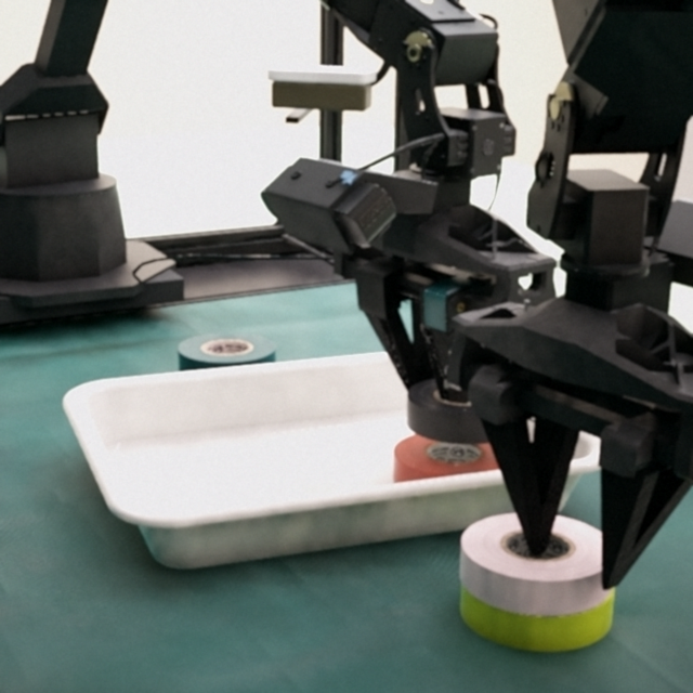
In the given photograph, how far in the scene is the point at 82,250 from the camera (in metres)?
1.152

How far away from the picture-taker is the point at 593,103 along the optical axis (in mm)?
565

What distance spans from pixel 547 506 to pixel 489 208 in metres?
0.279

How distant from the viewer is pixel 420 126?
30.50 inches

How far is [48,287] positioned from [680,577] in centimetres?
60.5

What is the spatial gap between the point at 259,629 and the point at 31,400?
1.227 feet

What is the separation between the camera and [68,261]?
114.9 centimetres

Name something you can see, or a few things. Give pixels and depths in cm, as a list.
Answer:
- white container (330,432): 92.4 cm
- yellow tape (583,626): 66.0 cm

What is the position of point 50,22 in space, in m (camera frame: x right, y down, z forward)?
(-0.235, -0.258, 1.089)

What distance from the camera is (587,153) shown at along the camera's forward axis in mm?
596

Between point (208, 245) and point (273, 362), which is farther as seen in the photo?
point (208, 245)

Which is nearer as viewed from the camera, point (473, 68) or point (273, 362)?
point (473, 68)

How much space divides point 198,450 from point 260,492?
0.256 feet

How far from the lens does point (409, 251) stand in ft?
2.588

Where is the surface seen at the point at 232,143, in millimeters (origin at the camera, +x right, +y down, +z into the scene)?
(-220, -392, 2642)

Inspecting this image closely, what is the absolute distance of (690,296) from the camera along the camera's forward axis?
5.335ft

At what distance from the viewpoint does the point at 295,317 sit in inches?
47.06

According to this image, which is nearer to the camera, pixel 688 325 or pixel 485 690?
pixel 485 690
